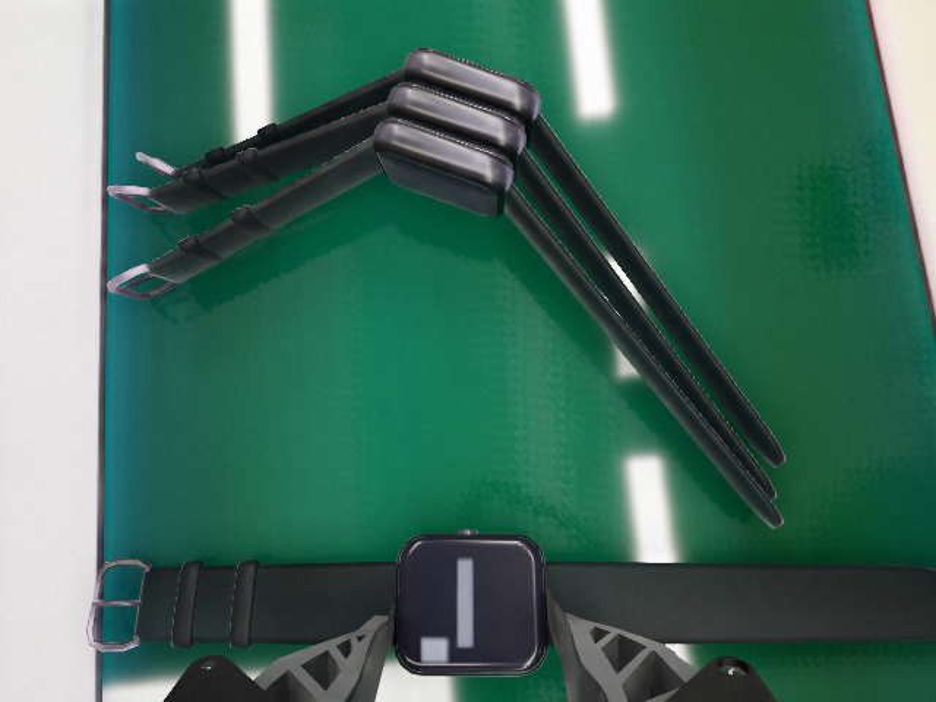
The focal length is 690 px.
1. In the wrist cam view, is the black watch at x=446, y=171 up or down from where the gripper points, and by how much? Round it.
In the gripper frame, the vertical correction needed to align with the black watch at x=446, y=171 is 0.12 m up.
